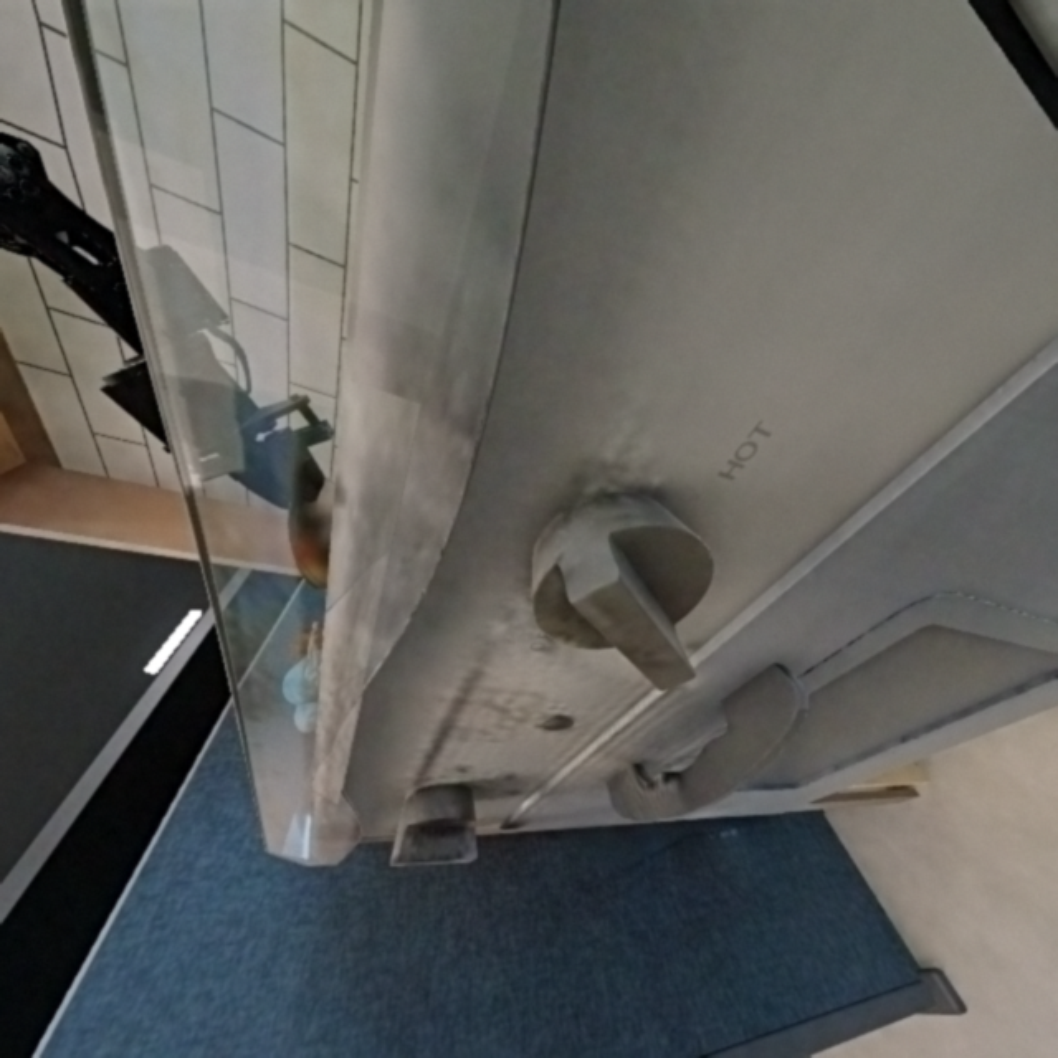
sensor-to-stove knob at pixel <627, 561> distance: 6.5 centimeters
breadth of the stove knob at pixel <627, 561>: 3.9 centimeters
the oven door at pixel <918, 632> depth estimate: 13.3 centimeters
